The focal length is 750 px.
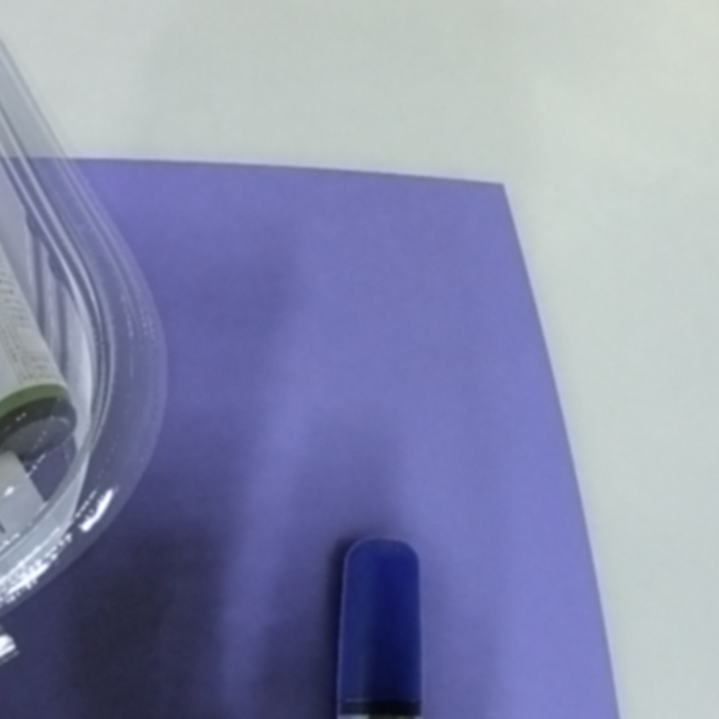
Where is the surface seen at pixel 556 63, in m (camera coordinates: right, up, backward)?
(0.081, 0.122, -0.286)

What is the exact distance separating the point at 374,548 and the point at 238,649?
0.126 ft

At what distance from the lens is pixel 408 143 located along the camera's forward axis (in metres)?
0.244

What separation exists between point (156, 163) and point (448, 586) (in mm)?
145

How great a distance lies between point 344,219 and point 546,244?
2.63 inches

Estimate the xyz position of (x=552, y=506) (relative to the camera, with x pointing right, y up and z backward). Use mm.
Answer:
(50, -39, -189)

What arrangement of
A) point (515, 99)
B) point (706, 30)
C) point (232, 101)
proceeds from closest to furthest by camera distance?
point (232, 101) < point (515, 99) < point (706, 30)

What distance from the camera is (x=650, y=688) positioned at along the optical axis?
17.2 cm

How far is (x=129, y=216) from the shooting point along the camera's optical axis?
0.204 meters

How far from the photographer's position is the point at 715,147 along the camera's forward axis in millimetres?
286

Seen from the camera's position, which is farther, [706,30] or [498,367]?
[706,30]

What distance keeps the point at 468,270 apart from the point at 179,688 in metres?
0.140

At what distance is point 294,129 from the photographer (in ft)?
0.773

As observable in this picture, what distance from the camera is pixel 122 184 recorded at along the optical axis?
0.686 feet

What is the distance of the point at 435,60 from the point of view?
26.9 centimetres

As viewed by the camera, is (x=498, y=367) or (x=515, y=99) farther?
(x=515, y=99)

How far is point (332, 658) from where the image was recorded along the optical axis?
0.526 feet

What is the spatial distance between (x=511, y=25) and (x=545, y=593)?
9.11 inches

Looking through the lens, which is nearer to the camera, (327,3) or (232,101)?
(232,101)

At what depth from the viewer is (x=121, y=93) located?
22.9 centimetres

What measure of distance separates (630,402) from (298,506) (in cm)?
10.4

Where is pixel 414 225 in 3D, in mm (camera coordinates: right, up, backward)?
(17, 40, -224)

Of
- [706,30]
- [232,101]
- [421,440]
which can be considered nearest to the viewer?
[421,440]
